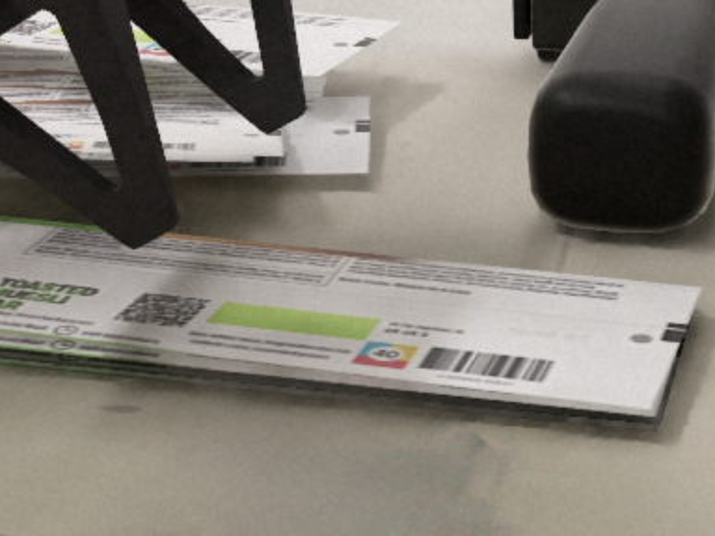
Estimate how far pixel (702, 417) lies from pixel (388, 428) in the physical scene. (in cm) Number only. 7.5
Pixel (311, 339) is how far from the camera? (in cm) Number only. 48.3
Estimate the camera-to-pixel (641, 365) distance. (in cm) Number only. 46.4
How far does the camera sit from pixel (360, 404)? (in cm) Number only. 46.8
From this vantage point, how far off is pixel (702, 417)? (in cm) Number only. 45.8
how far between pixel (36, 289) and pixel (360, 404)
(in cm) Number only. 10.4
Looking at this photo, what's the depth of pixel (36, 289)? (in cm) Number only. 51.7
